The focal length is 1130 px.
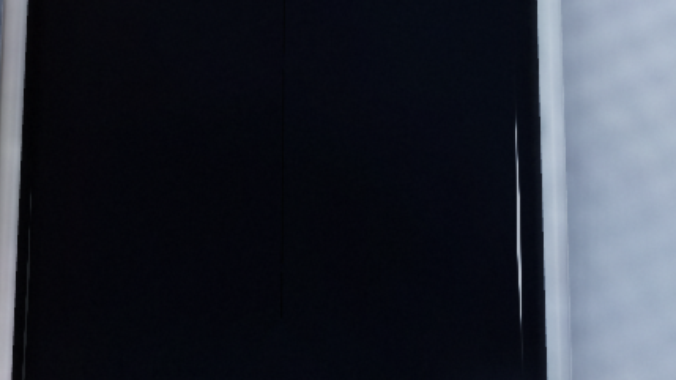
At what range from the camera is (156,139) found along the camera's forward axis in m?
0.155

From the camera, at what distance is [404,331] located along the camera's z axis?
154 millimetres

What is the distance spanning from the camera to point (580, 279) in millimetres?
169

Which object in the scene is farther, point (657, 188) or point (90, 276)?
point (657, 188)

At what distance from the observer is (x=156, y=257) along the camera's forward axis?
152mm

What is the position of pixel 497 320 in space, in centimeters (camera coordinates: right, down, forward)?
(2.2, 1.8, 15.6)

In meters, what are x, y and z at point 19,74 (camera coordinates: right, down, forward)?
(-0.044, -0.016, 0.153)

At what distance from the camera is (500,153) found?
6.30 inches

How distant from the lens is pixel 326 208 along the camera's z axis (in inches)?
6.13

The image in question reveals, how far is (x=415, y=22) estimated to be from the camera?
0.531ft

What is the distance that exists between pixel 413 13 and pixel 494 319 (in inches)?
1.75

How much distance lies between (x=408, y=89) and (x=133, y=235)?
0.044 meters

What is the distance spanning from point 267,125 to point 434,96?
0.078ft

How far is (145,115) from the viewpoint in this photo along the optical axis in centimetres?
15.5

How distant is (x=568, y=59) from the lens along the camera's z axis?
0.174 meters

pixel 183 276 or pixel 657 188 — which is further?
pixel 657 188

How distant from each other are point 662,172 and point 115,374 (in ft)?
0.281

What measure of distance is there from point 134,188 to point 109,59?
19 mm

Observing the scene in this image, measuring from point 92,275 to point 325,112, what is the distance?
39 millimetres

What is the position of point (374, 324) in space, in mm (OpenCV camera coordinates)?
(5, 18, 154)
